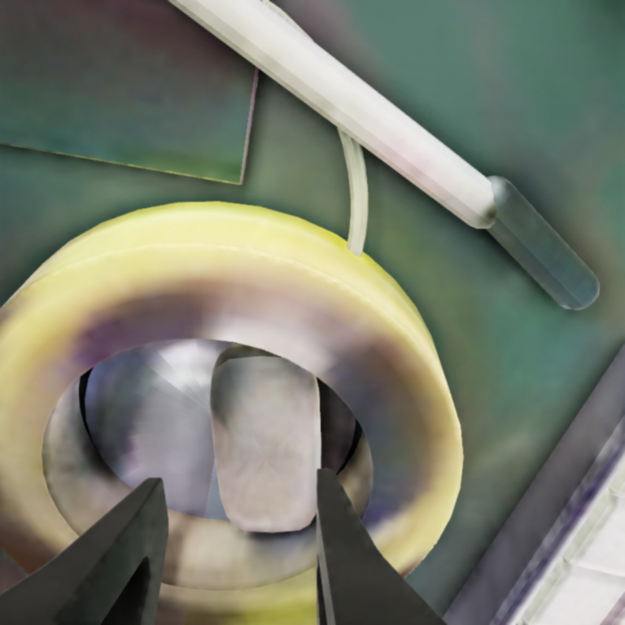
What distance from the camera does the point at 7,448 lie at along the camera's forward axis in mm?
118

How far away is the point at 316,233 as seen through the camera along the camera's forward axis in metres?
0.116

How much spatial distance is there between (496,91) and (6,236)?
0.095 metres

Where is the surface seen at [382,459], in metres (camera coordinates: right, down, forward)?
(0.013, 0.028, 0.119)

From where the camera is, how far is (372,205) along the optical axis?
0.119m

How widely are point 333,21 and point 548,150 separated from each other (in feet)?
0.147

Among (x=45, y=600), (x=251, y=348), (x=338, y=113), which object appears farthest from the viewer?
(x=251, y=348)

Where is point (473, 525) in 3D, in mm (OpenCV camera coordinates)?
(41, 54, 158)

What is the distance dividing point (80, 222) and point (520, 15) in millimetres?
87

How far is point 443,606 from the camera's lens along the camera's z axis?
0.173 m

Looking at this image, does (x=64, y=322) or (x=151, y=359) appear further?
(x=151, y=359)

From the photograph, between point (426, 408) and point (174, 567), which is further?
point (174, 567)

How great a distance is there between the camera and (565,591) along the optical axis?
0.467 feet

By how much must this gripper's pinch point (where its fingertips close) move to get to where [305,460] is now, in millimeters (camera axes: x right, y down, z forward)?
(13, -6, 5)

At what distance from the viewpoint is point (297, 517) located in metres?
0.138

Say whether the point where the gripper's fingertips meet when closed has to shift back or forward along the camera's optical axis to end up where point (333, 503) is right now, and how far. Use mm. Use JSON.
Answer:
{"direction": "back", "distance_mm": 22}

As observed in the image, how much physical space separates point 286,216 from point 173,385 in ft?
0.149

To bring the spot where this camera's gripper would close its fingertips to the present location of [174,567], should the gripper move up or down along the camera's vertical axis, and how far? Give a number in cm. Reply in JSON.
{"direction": "down", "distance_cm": 2.0}

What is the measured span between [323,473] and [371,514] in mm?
17

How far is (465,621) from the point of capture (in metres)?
0.162

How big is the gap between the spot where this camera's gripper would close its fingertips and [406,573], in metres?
0.040

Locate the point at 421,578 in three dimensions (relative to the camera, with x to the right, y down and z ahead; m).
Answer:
(0.029, 0.071, 0.167)

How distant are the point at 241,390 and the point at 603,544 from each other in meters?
0.086

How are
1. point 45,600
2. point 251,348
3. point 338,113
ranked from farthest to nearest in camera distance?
point 251,348, point 338,113, point 45,600

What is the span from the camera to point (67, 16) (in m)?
0.101

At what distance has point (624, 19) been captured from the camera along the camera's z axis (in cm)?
10.4

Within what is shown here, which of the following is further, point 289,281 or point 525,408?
point 525,408
